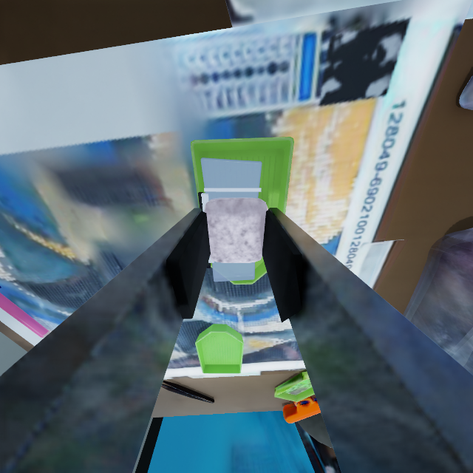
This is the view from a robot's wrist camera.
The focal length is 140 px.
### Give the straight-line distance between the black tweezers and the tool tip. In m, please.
0.290

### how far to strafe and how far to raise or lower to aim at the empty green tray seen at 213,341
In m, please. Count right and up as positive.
(-0.024, -0.143)

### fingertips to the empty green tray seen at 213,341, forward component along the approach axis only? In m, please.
0.017

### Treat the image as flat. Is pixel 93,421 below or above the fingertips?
below

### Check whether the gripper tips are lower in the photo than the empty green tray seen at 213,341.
no

